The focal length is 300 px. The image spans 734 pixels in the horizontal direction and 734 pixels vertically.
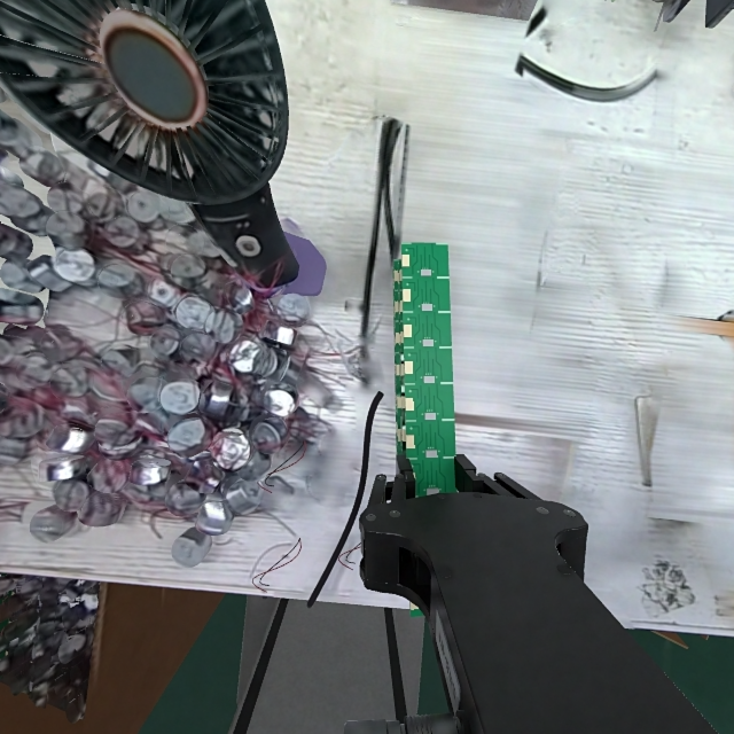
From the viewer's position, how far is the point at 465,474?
0.167 metres

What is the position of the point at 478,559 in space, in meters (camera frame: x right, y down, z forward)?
(0.036, 0.062, 0.097)

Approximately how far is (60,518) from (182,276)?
0.630 feet

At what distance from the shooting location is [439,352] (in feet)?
0.624

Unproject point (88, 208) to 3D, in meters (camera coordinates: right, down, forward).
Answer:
(-0.209, -0.119, 0.228)

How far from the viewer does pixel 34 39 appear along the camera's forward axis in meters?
0.087

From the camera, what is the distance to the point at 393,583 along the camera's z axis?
0.112 metres

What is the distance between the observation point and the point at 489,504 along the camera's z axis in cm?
12.8

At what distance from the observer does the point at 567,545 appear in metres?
0.112

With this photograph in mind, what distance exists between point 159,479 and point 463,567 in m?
0.212

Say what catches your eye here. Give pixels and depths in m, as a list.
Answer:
- loose grey motor (217, 524): 0.207 m
- circuit board strip (437, 458): 0.184 m

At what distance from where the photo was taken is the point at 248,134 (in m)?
0.120

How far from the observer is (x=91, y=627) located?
406 mm

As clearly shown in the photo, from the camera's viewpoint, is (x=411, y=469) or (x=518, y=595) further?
(x=411, y=469)

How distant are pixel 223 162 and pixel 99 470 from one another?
21.4 cm

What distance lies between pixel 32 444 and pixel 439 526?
0.295 m

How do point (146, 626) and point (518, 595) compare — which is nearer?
point (518, 595)

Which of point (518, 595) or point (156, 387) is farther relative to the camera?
point (156, 387)
